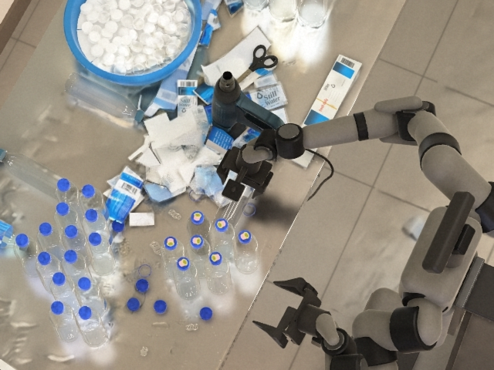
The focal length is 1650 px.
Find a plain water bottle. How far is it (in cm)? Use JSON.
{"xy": [99, 254], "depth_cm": 370.8}
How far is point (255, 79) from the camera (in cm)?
401.5
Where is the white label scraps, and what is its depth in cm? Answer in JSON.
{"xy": [169, 131], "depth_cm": 396.6}
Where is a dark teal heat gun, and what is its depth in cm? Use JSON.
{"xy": [224, 93], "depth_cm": 377.9}
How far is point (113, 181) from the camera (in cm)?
393.2
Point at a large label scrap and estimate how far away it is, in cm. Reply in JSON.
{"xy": [237, 64], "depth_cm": 403.0}
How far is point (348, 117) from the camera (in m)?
3.669
